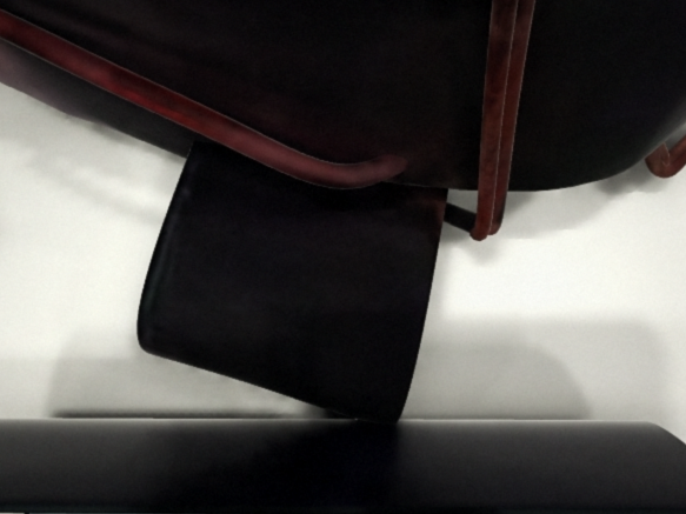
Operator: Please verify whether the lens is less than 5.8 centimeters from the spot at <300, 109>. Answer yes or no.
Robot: No.
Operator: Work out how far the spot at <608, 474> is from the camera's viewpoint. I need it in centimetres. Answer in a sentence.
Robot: The estimated depth of the spot at <608, 474> from the camera is 11 centimeters.
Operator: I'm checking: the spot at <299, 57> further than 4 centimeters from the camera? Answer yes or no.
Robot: Yes.
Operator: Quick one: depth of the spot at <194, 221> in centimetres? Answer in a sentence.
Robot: The spot at <194, 221> lies at roughly 13 centimeters from the camera.
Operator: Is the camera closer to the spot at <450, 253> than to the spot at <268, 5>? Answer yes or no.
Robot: No.
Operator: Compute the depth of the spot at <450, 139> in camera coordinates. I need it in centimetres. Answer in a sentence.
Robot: Seen from the camera, the spot at <450, 139> lies at a depth of 11 centimeters.
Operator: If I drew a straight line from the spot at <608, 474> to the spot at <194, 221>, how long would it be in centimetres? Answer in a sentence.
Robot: distance from the spot at <608, 474> to the spot at <194, 221> is roughly 10 centimeters
